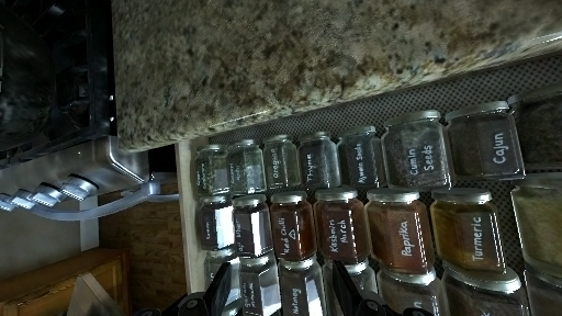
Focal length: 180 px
(1) Is the gripper pointing at the spice jar seen at [322, 164] tightly enough, meaning within 40 millimeters? True or false?
Solution: False.
(2) Gripper needs to go left or right to reach point [546, 87]?
Solution: right
(3) Horizontal and vertical move so the jaws point at the stove knob seen at [71, 188]? [millimeters]
Solution: left: 387 and up: 32
(4) Alignment to point [382, 132], two components please: lateral and vertical. [millimeters]
Solution: right: 167 and up: 130
(5) I wonder which is closer to the gripper fingertips, point [355, 268] or the dark spice jar seen at [485, 149].
Solution: point [355, 268]
(6) Along the gripper's axis, how far is the spice jar seen at [322, 164] ahead of the jaws? [millimeters]
Solution: 126
(7) How far in the gripper's pointing direction does the stove knob seen at [71, 188] lie beyond the fingertips? [millimeters]
Solution: 186
(8) According to the camera on the gripper, do we move up or down to point at point [546, 87]?
Solution: up
